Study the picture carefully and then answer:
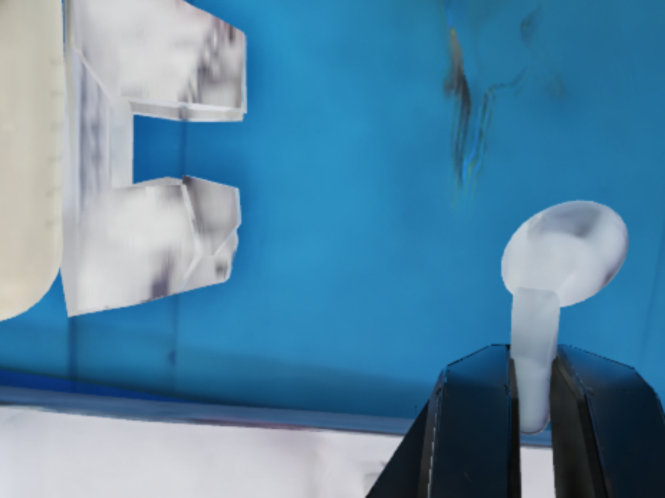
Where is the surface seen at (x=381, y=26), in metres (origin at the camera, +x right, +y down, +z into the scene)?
(0.010, -0.041, 0.147)

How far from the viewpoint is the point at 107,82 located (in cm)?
13.2

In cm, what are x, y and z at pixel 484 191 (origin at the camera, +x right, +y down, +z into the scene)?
(3.1, -1.1, 14.9)

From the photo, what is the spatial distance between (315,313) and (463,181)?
0.040 m

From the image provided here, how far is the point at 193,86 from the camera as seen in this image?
13.4cm

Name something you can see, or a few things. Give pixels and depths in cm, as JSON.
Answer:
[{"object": "cream rounded casing", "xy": [10, 161], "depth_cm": 11.1}, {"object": "earbud", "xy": [568, 257], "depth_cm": 8.9}]

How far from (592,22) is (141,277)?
0.098 meters

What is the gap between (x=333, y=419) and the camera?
147mm

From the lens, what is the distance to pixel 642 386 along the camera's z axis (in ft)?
0.235

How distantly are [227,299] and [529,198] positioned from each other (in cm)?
6.3

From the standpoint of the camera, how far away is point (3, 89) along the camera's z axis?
0.109 metres

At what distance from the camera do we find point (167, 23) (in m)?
0.134

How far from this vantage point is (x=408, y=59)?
148 mm

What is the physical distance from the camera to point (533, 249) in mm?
90

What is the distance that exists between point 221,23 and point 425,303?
0.203 ft
